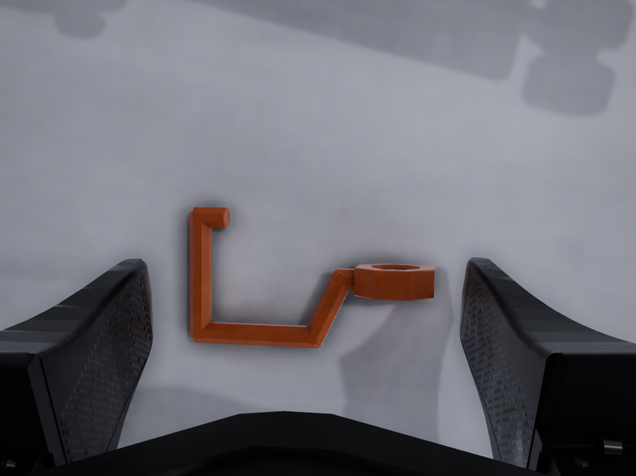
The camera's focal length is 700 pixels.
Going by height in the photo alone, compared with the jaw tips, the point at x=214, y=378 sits lower.
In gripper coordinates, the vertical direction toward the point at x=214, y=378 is down.
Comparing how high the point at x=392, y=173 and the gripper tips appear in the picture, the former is higher.
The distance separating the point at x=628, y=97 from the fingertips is 0.11 m.
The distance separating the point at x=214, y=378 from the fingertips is 0.04 m.
